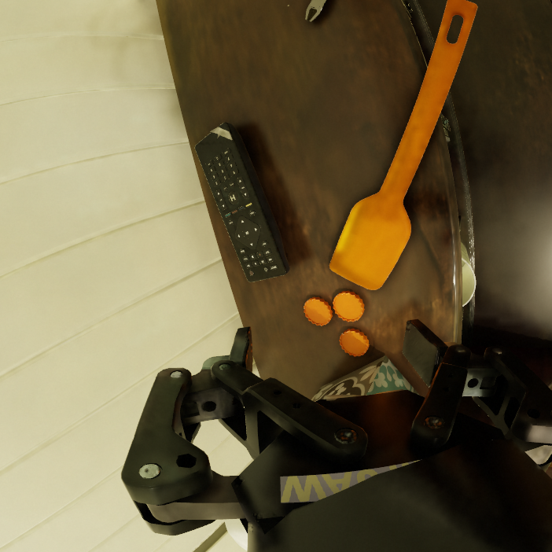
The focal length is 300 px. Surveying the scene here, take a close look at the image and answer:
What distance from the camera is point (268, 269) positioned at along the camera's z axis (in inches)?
11.76

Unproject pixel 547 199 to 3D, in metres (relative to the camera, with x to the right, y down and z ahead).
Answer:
(0.405, -0.110, 0.311)

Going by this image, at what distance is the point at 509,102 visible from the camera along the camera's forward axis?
0.292m

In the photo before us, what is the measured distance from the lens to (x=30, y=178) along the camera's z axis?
0.689 ft

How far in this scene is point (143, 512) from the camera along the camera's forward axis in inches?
2.39

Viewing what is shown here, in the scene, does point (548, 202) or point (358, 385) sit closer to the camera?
point (358, 385)

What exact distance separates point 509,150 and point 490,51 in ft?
0.499

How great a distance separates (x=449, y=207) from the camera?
0.665 ft

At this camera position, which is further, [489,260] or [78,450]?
[489,260]

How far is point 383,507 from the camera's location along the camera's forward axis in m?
0.033

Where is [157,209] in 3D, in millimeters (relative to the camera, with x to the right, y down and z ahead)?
(-138, -77, 328)

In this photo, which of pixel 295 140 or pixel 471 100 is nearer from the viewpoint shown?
pixel 295 140

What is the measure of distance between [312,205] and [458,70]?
1.102 ft

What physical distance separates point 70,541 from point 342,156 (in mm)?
515

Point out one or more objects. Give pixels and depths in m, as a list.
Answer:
- spatula (358, 251): 0.253 m
- orange disc (349, 337): 0.303 m
- remote control (239, 196): 0.285 m

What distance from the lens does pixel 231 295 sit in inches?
16.56

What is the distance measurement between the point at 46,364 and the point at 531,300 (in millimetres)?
666

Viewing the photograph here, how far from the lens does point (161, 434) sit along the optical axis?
0.074 metres
